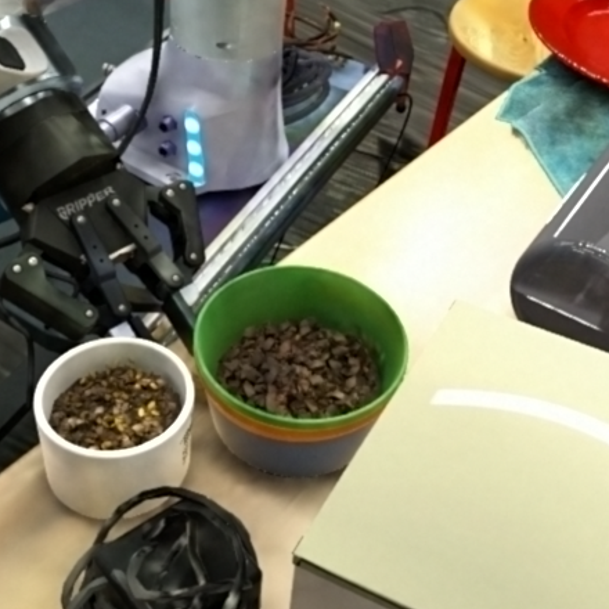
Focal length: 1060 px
Q1. Compare the depth of the spot at column 60, row 104 and the box at pixel column 525, row 587. Which is farther?
A1. spot at column 60, row 104

Q2. Looking at this photo, would you say the spot at column 601, row 67 is nearer to the camera than the spot at column 508, row 50? Answer yes or no.
A2. yes

Q3. how far the box at pixel column 525, row 587 from the spot at column 60, row 104
Use m. Number only.
A3. 0.393

Q4. As seen in the photo, which lies farther from the camera: the spot at column 337, row 597 or the spot at column 86, row 112?
A4. spot at column 86, row 112

Q5. How far is the spot at column 540, row 438 from the spot at column 86, row 112, in m? Number only.
A5. 0.357

Q6. Estimate the camera's range to the spot at column 540, row 438. Use m. Number only.
A6. 0.435

